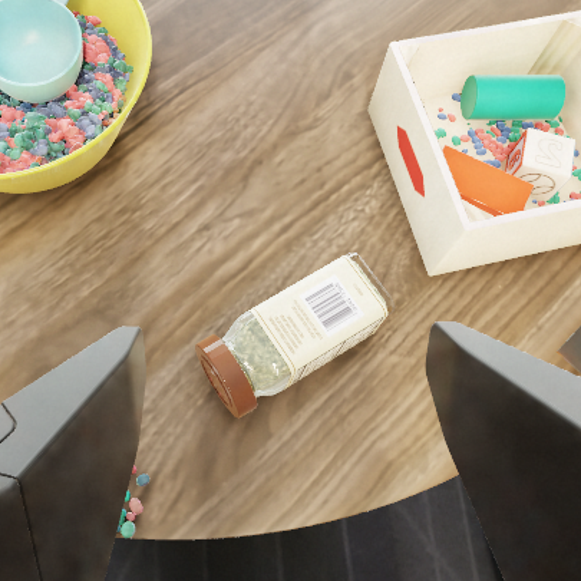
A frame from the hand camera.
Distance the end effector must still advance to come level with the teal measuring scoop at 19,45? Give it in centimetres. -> 33.1 centimetres
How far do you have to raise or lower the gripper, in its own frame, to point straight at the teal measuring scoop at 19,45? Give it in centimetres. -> up: 3.3 centimetres
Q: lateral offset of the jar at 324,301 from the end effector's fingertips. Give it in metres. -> right: 0.041 metres
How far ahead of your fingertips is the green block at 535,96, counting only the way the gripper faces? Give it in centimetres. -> 32.5 centimetres
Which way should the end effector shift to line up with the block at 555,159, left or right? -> right
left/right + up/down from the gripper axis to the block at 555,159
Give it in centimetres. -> right: 19.1 centimetres / down: 3.0 centimetres
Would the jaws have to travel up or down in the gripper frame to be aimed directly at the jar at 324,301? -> down
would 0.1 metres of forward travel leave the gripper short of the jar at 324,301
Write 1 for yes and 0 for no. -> 1
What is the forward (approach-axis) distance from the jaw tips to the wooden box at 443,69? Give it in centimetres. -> 33.6 centimetres
